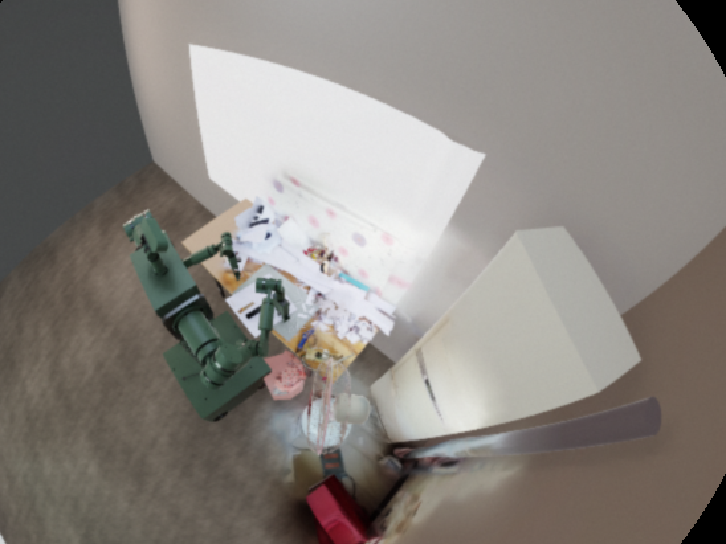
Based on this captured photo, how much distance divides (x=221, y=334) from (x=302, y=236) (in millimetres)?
867

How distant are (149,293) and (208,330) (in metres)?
0.255

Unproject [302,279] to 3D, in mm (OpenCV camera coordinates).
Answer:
(-360, 47, 1763)

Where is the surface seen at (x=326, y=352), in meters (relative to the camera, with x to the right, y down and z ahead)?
(-0.181, 0.409, 1.468)

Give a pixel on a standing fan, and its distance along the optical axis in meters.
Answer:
(346, 409), 1.154 meters

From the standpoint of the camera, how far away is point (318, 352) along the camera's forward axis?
1.494 metres

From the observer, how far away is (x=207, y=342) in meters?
0.870

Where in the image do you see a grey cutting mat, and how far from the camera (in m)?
(294, 324), 1.608 m

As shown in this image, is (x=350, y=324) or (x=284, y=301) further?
(x=350, y=324)

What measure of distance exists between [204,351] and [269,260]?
1003 mm

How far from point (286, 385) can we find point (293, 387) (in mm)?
54

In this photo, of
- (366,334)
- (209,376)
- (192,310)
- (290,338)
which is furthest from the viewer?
(366,334)

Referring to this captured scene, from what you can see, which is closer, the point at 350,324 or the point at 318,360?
the point at 318,360

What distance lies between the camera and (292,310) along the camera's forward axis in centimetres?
164.8

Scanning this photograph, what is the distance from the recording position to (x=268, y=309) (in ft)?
4.035

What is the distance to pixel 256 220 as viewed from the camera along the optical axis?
183.2cm

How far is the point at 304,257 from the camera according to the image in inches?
70.40

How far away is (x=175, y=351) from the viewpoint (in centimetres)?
169.0

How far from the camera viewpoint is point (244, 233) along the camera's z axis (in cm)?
175.5
